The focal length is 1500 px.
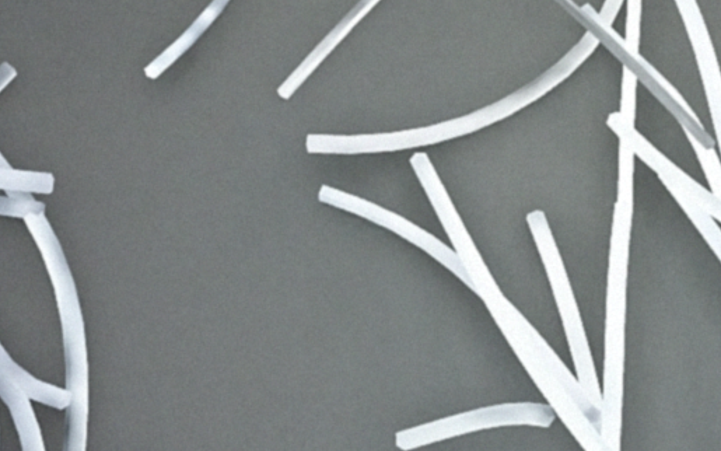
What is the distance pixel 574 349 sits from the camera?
0.337 meters

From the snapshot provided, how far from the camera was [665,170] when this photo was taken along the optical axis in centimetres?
34.2

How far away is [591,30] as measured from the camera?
1.073 feet

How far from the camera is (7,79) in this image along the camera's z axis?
374 millimetres

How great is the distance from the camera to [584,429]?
29.7 cm

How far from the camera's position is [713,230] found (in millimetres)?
340
